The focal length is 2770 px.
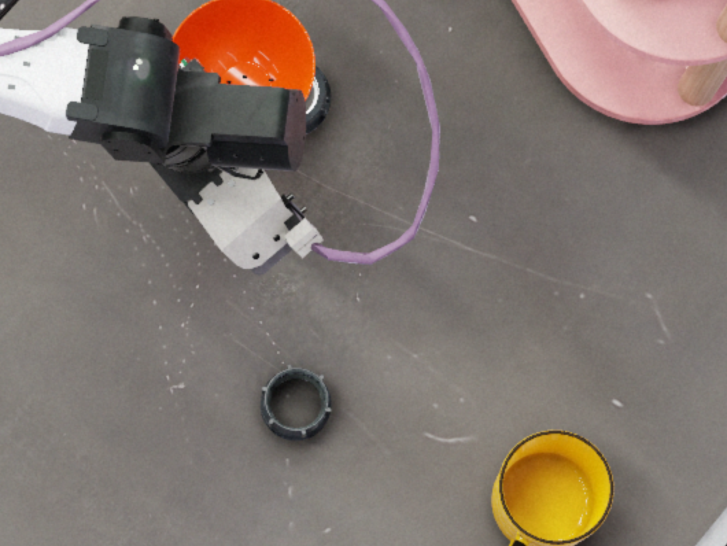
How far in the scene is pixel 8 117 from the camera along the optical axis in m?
2.261

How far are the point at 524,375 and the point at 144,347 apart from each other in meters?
0.307

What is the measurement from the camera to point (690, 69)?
87.06 inches

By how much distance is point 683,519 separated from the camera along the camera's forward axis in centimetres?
221.9

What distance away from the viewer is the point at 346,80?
228.4 centimetres

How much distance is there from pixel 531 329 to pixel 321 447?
0.644 feet

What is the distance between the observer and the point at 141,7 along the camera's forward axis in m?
2.288

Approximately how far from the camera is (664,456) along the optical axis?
87.76 inches

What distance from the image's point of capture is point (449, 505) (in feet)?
7.254

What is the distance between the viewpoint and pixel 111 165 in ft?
7.406

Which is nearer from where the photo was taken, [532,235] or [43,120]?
[43,120]

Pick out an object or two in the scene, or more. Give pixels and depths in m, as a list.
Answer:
- yellow mug (561, 505): 2.211 m
- dark grey pipe ring (325, 394): 2.194 m

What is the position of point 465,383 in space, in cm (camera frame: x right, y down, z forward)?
(8.2, 8.9, 223.3)

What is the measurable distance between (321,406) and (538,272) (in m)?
0.212

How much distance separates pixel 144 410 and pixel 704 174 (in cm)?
49.9

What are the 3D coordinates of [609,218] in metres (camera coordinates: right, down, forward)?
(0.202, -0.044, 2.270)

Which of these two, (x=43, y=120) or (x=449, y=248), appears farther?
(x=449, y=248)
